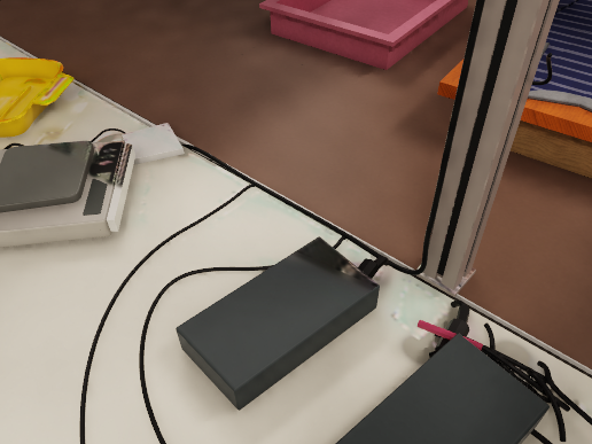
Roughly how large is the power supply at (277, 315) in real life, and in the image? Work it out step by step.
Real size ≈ 18.8 cm
Edge pixels: (203, 372), (350, 261)
Size in pixels = √((350 - 203)² + (372 - 261)²) = 184 px
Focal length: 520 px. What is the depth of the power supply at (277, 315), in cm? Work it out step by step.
Distance from the camera = focal length × real size / size in pixels = 520 × 18.8 / 184 = 53.1 cm
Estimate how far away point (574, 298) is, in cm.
56.6
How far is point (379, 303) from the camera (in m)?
0.57
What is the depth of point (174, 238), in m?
0.65
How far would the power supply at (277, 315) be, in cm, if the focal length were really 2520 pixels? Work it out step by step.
Distance from the camera = focal length × real size / size in pixels = 2520 × 18.8 / 184 = 257.5 cm
